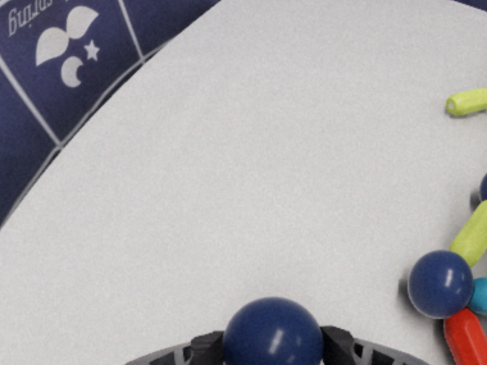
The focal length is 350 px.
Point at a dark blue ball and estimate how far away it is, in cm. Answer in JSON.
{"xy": [280, 352], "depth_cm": 9.7}
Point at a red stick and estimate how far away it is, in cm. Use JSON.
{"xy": [464, 342], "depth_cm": 13.4}
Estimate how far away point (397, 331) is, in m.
0.162
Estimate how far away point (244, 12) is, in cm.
36.3
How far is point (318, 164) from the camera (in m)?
0.223
